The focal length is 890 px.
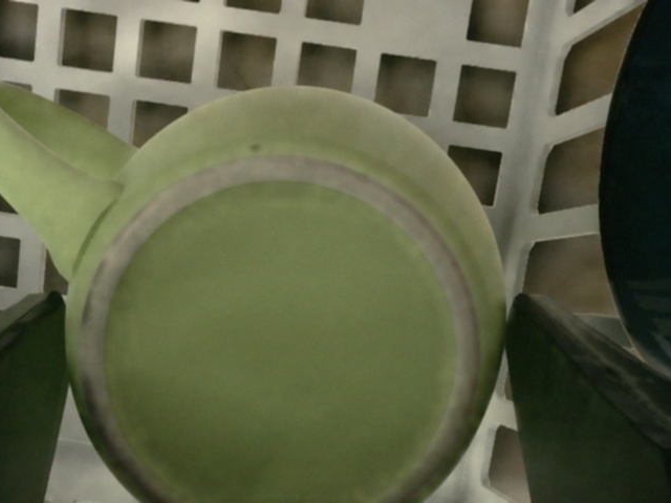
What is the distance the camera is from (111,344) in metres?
0.124

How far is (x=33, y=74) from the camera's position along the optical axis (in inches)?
8.93

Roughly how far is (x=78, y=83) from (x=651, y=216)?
0.144 metres

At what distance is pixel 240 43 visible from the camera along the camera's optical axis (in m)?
0.238

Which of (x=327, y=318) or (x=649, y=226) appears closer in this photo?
(x=327, y=318)

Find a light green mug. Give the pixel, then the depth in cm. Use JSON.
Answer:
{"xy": [334, 354], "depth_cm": 12.5}

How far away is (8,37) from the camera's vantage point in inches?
9.45

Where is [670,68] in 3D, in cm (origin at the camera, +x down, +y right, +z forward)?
(-3.1, 5.7, 15.3)

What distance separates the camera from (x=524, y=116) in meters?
0.224

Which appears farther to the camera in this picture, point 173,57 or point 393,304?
point 173,57

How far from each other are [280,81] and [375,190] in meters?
0.112

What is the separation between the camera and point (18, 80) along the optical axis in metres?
0.227

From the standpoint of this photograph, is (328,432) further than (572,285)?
No

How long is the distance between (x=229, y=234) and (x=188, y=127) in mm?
25

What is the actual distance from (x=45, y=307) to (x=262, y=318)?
0.120 feet

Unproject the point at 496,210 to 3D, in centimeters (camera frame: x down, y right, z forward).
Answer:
(-1.1, 4.1, 22.8)

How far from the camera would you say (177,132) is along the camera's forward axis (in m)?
0.140

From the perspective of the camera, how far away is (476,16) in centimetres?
23.4
